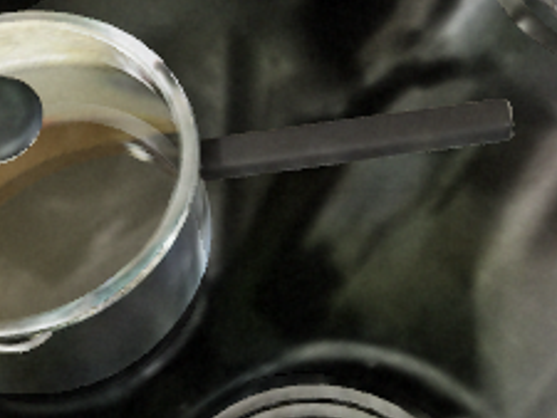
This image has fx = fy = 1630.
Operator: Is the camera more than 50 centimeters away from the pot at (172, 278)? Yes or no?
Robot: yes
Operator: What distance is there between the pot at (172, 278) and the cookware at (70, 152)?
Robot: 8.8 centimeters
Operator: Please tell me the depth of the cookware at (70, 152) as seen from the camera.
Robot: 84.4 centimeters
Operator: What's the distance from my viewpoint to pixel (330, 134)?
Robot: 87.8 centimeters
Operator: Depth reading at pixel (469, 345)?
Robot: 91.3 centimeters
